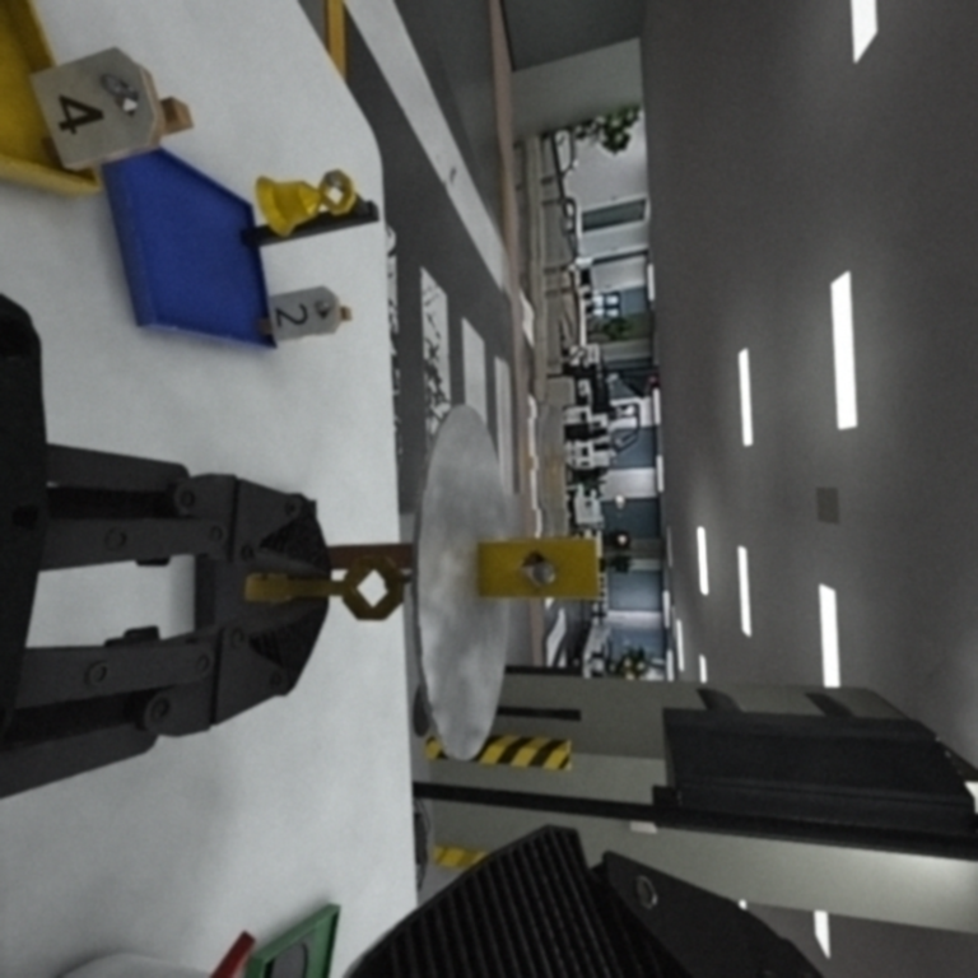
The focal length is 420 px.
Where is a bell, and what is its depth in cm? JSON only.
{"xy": [304, 198], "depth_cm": 30.0}
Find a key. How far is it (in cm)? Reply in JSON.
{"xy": [288, 590], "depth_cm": 18.3}
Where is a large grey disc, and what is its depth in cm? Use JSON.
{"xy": [459, 627], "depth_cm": 18.9}
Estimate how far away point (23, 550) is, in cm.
6.2
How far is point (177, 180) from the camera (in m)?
0.300
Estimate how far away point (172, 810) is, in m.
0.278
